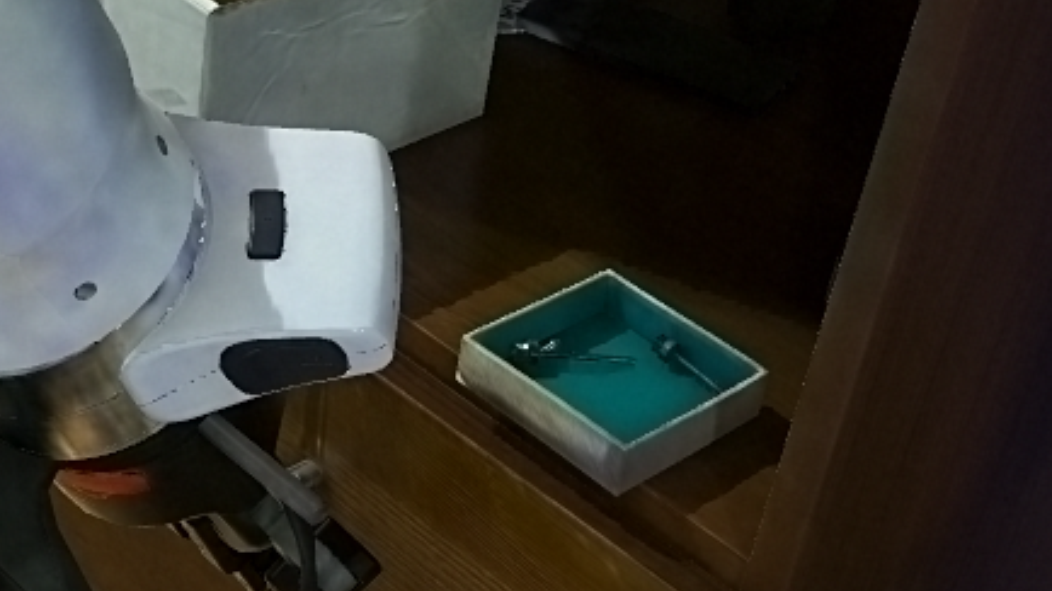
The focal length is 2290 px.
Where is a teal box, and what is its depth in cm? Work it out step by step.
Location: (609, 313)
Opposite edges: (522, 310), (707, 444)
Span in the image = √((707 − 522)² + (444 − 310)²) = 228 px
Physical span ≈ 7.6 cm
Distance = focal length × physical span ÷ span in the image = 2290 × 7.6 ÷ 228 = 76.3 cm
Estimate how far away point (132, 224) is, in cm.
54.7
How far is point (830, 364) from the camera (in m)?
0.64
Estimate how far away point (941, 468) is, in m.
0.72
